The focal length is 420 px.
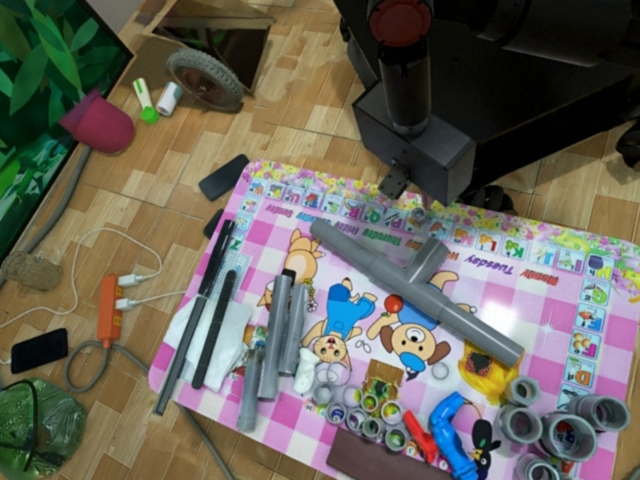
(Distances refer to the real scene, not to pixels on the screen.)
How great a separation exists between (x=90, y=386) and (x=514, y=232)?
1.066 meters

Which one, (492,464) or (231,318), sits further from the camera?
(231,318)

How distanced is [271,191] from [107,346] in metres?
0.668

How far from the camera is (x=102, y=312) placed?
1132mm

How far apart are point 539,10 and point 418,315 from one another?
417 millimetres

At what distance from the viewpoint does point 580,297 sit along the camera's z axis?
577 mm

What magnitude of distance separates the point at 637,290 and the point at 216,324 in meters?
0.623

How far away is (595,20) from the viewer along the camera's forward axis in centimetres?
34.1

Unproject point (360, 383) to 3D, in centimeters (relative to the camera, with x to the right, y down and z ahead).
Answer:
(5.9, 21.0, 61.5)

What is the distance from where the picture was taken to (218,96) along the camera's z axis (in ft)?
4.250

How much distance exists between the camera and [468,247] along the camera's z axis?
0.645 metres

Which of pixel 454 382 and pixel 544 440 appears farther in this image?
pixel 454 382

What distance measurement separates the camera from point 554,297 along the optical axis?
0.586m

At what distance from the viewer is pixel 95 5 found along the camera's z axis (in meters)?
1.506

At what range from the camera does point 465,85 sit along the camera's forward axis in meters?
0.771

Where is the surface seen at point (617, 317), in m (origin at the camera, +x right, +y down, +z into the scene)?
(0.402, 0.104, 0.556)

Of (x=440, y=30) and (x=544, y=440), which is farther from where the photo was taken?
(x=440, y=30)
